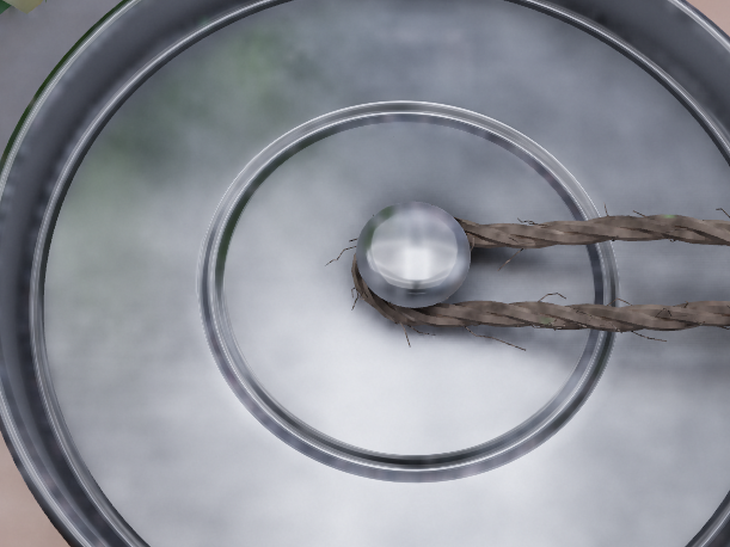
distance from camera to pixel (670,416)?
4.2 inches
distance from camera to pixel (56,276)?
4.3 inches
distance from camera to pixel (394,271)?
4.0 inches
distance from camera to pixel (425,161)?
4.5 inches
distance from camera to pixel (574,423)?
4.1 inches
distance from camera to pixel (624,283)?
4.4 inches
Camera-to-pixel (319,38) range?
4.8 inches
